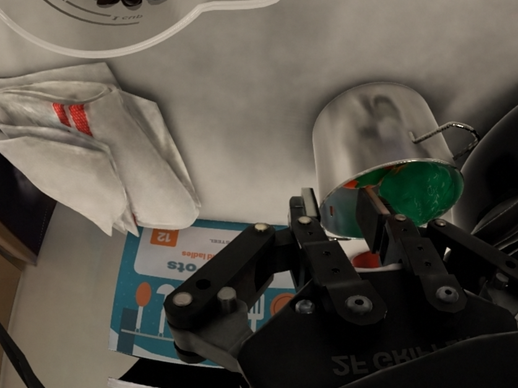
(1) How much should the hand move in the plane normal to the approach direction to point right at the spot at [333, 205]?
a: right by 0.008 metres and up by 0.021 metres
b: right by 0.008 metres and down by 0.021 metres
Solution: b
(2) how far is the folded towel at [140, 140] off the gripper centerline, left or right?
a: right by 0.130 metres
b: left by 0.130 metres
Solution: b
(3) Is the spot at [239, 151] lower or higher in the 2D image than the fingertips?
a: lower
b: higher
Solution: b
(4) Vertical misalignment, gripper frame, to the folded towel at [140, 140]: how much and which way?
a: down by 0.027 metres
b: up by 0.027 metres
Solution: b
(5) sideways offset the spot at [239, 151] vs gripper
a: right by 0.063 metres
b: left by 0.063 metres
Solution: b
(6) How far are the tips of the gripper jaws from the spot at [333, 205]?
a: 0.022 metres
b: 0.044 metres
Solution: b
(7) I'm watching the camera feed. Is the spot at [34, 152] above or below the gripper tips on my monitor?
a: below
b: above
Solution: b
